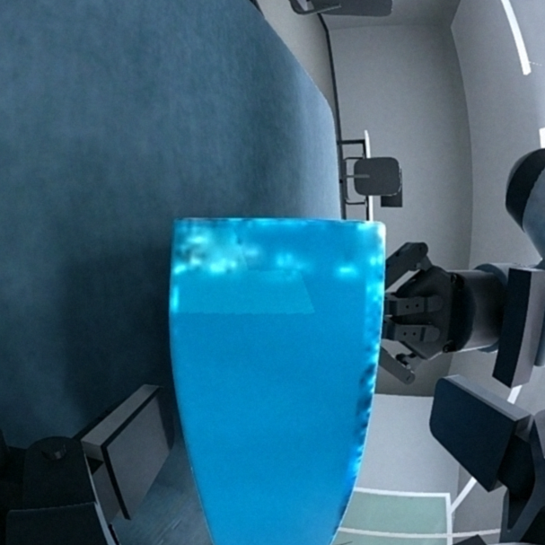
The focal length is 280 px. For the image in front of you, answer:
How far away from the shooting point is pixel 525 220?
0.675ft

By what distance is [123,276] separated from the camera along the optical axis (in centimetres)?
11.2

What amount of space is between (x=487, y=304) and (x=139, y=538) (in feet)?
0.968

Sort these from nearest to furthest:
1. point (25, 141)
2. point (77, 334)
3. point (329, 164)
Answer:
point (25, 141), point (77, 334), point (329, 164)

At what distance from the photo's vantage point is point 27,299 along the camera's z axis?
70 mm

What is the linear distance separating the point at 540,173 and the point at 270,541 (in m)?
0.347

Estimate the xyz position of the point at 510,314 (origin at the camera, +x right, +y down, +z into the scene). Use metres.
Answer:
(0.181, 0.033, 0.160)

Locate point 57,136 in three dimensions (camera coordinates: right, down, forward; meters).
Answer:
(-0.078, -0.049, 0.073)

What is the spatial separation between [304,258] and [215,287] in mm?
23

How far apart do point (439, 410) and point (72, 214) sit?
0.477 feet

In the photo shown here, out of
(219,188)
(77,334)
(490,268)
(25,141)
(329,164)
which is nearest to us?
(25,141)

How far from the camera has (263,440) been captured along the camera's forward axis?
0.069 meters

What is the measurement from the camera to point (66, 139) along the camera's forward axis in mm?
78

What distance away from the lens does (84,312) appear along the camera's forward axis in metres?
0.093

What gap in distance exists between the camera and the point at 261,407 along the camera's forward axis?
2.66 inches

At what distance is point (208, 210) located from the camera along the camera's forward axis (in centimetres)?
17.1

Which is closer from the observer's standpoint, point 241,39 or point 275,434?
point 275,434

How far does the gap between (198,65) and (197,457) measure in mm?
203

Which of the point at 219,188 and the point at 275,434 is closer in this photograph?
the point at 275,434

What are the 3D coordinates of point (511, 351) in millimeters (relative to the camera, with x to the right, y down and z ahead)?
(181, 60, 155)

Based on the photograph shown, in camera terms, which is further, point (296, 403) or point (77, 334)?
point (77, 334)

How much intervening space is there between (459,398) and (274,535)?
3.32 inches

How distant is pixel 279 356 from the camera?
0.219 feet
